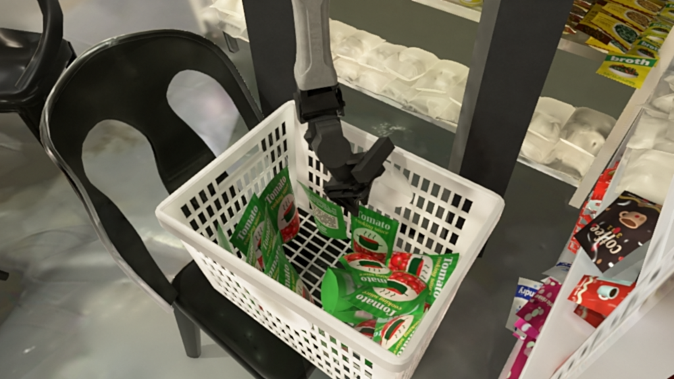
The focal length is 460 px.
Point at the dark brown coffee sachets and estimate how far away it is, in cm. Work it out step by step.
Pixel: (603, 245)
Edges: (605, 208), (639, 246)
Size in the image = sqrt((639 - 605)^2 + (246 - 208)^2) = 51 px
Actual size: about 9.2 cm
Distance = focal length * actual size / size in the image = 460 * 9.2 / 51 = 83.0 cm
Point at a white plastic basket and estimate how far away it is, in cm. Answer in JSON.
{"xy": [478, 220], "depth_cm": 80.6}
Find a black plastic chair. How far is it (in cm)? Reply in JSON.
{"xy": [121, 69], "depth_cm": 88.3}
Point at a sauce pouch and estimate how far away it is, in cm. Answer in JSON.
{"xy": [366, 269], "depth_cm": 90.3}
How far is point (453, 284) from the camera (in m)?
0.65
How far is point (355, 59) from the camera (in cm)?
199.3
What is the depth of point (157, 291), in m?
0.92
